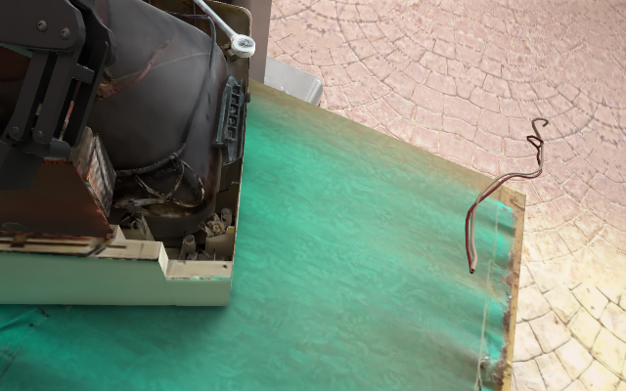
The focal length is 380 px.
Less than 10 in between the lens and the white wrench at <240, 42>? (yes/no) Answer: No
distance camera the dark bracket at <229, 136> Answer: About 19.0 in
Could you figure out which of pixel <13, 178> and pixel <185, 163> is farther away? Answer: Pixel <185, 163>
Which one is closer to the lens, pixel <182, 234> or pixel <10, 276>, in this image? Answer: Pixel <10, 276>
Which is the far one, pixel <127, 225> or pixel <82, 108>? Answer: Pixel <127, 225>
